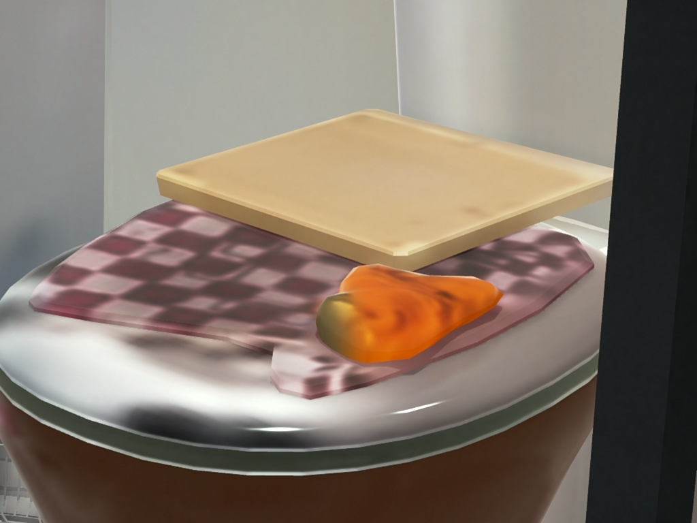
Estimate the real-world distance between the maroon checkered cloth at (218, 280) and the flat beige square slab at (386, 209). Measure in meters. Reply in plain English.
Estimated: 0.16 m.
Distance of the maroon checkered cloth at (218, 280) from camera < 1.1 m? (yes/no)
No
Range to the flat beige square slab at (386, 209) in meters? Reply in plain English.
Roughly 1.73 m from the viewpoint.
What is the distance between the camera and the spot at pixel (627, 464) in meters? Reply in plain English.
The depth is 1.32 m.
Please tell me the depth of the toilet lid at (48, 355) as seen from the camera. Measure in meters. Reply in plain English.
It's roughly 1.52 m from the lens.
